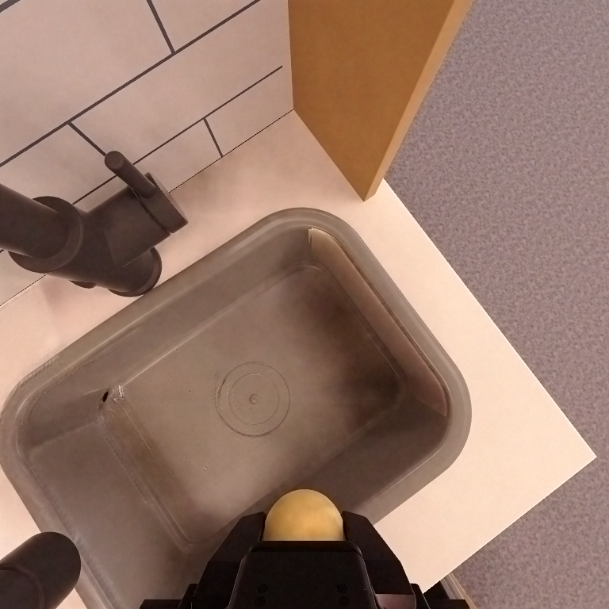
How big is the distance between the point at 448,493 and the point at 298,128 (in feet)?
0.780

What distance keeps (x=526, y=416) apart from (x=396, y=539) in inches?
4.06

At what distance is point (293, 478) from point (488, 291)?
0.794 metres

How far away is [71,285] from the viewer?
19.1 centimetres

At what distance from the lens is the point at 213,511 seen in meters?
0.237

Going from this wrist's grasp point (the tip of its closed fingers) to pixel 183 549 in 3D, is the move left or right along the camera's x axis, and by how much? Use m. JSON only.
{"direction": "left", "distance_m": 0.089}

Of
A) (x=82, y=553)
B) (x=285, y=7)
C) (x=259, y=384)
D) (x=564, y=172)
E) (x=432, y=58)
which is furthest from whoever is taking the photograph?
(x=564, y=172)

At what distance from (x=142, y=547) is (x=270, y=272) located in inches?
8.03

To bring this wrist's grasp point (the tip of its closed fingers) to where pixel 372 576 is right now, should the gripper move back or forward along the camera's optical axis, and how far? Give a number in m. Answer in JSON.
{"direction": "back", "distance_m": 0.041}

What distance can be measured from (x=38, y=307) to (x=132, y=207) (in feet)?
0.349

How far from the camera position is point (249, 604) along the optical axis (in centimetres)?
5.9

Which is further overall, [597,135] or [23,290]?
[597,135]

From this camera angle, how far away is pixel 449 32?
0.088 m

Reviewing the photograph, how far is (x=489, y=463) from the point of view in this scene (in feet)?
0.596

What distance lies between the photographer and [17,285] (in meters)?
0.184

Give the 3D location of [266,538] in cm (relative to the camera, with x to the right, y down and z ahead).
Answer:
(-1.5, 9.2, 12.3)

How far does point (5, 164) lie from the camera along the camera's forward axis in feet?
0.400

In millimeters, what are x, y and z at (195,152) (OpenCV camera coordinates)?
(-63, -87, 181)

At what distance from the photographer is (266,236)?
18.8 centimetres

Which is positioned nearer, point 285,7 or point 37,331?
point 285,7

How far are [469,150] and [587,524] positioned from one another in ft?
3.310

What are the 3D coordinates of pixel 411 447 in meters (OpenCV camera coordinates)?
(0.065, 0.087, 0.191)

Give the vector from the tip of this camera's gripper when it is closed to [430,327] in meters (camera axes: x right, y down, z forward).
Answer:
(0.076, -0.088, 0.051)

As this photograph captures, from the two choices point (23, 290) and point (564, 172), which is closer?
point (23, 290)

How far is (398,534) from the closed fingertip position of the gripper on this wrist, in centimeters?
7.3

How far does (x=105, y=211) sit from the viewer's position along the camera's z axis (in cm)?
14.2

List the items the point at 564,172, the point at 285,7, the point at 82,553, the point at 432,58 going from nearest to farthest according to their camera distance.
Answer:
the point at 432,58
the point at 285,7
the point at 82,553
the point at 564,172
